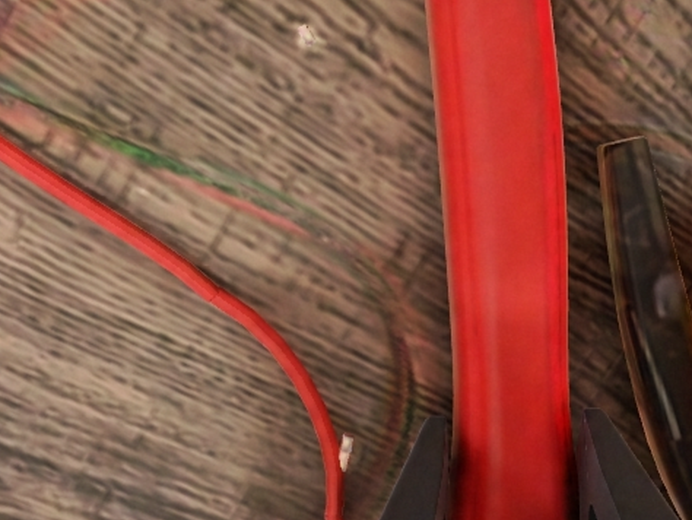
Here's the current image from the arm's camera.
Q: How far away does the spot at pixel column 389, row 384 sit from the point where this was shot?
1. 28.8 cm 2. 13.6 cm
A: 2
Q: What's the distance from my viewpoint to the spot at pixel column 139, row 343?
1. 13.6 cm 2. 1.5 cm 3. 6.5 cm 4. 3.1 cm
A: 1
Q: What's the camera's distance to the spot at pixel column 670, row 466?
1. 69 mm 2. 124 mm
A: 2
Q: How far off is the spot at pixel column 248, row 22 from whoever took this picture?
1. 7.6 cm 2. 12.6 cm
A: 2
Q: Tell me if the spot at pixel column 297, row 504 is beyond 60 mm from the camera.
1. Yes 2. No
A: 1
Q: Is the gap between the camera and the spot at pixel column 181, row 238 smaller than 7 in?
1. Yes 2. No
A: 1
